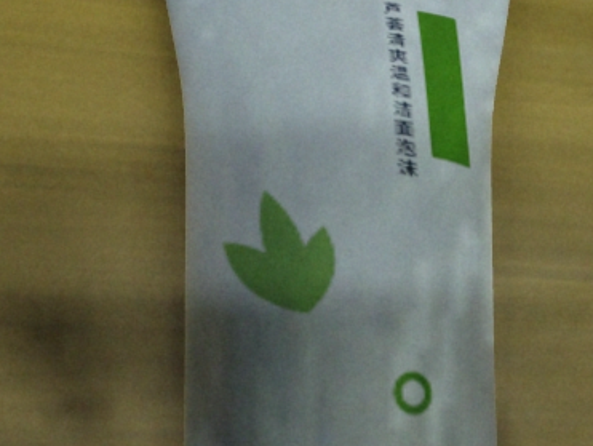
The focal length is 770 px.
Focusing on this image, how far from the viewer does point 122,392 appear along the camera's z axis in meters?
0.125

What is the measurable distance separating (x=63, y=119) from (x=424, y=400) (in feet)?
0.256

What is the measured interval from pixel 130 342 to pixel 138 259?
0.013 meters

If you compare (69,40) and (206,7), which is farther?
(69,40)

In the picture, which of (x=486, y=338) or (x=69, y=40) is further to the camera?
(x=69, y=40)

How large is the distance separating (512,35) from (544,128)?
0.018 m

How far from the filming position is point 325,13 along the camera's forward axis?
4.32 inches

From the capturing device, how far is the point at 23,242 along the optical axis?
128 mm

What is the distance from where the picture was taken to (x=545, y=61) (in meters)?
0.138

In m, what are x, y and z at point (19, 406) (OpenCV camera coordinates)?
(-0.042, 0.028, 0.124)

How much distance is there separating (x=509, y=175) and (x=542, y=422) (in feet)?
0.141

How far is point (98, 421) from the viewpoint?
0.124m

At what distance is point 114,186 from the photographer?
0.130 metres

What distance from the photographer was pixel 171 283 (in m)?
0.128

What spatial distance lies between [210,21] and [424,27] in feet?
0.102

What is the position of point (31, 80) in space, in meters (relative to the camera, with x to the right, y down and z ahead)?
(-0.044, -0.024, 0.132)

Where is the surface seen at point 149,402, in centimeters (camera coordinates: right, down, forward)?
(-2.3, 2.8, 12.5)

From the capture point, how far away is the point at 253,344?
0.299ft

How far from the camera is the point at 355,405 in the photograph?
8.6 centimetres
